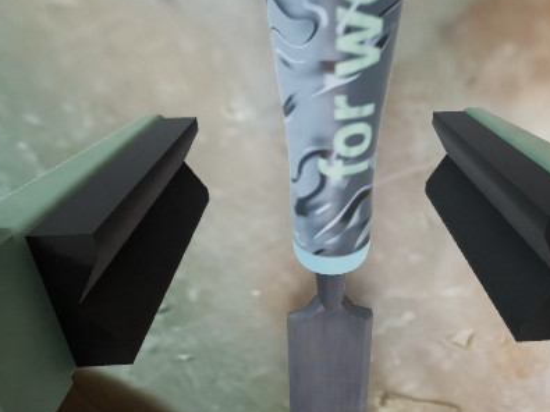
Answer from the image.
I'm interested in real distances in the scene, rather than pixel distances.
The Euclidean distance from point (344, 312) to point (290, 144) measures 71 mm.
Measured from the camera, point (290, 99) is 97 mm away.
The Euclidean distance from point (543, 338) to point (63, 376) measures 66 mm.
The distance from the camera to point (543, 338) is 54 mm.
